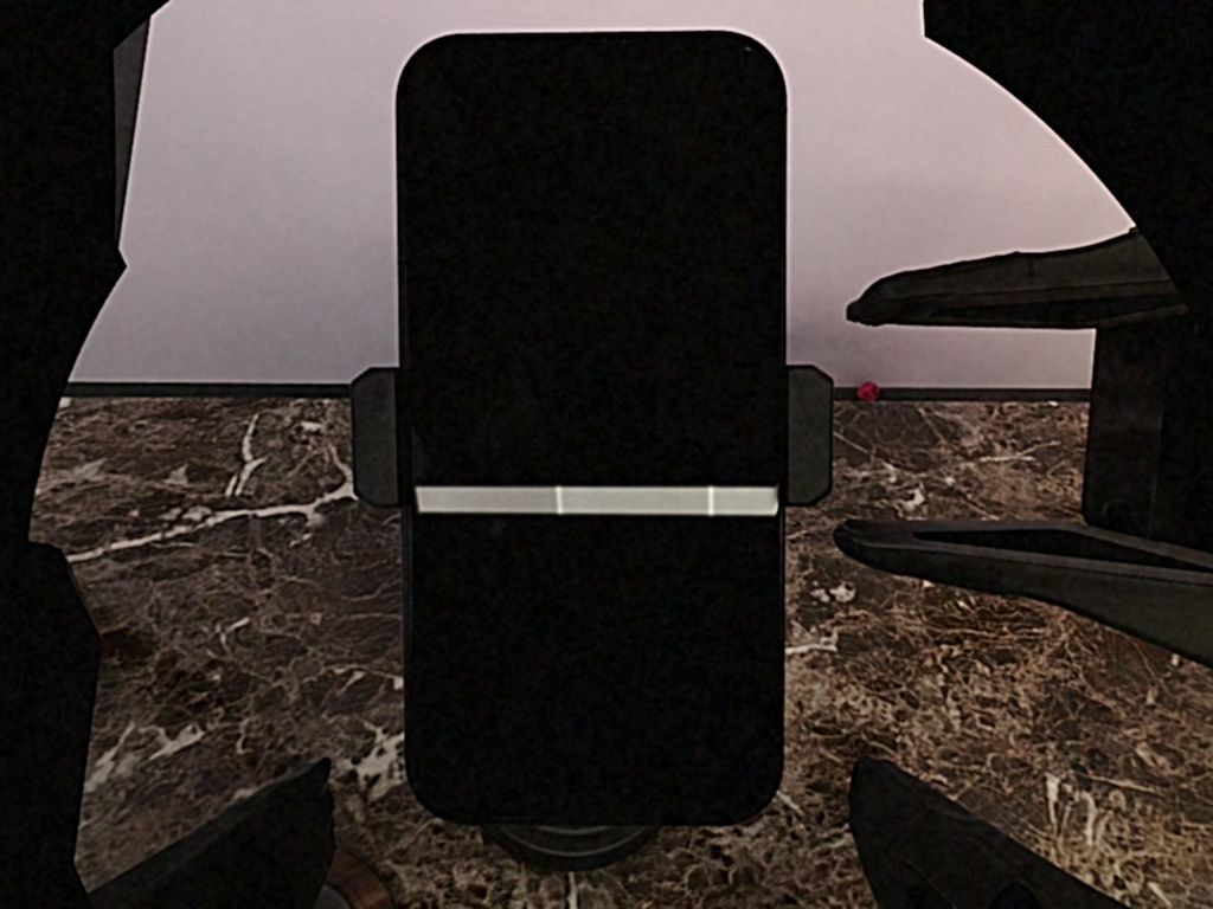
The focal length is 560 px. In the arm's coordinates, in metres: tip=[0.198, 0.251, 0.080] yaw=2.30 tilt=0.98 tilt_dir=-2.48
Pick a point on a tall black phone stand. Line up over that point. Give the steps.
Tall black phone stand: at (808, 406)
Going straight down, the gripper lands at: (589, 814)
Gap right in the picture ≈ 0.033 m
Gap up in the picture ≈ 0.052 m
Picture right, in the arm's axes = (cos(yaw), sin(yaw)) = (cos(2.30), sin(2.30)) = (-0.666, 0.746)
Picture up, in the arm's axes = (-sin(yaw), cos(yaw)) = (-0.746, -0.666)
Move = gap right · picture right + gap up · picture up = 0.033 · (-0.666, 0.746) + 0.052 · (-0.746, -0.666) = (-0.061, -0.010) m
Goal = tip + move = (0.198, 0.251) + (-0.061, -0.010) = (0.137, 0.241) m
Distance to move = √((-0.061)² + (-0.010)²) = 0.062 m
Lined up before the move (within 0.02 m)? 0.062 ≥ 0.02, so no
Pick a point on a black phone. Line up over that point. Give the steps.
Black phone: at (667, 220)
Going straight down, the gripper lands at: (589, 814)
Gap right in the picture ≈ 0.008 m
Gap up in the picture ≈ 0.079 m
Picture right, in the arm's axes = (cos(yaw), sin(yaw)) = (cos(2.30), sin(2.30)) = (-0.666, 0.746)
Picture up, in the arm's axes = (-sin(yaw), cos(yaw)) = (-0.746, -0.666)
Move = gap right · picture right + gap up · picture up = 0.008 · (-0.666, 0.746) + 0.079 · (-0.746, -0.666) = (-0.064, -0.047) m
Goal = tip + move = (0.198, 0.251) + (-0.064, -0.047) = (0.134, 0.204) m
Distance to move = √((-0.064)² + (-0.047)²) = 0.079 m
Lined up before the move (within 0.02 m)? 0.079 ≥ 0.02, so no
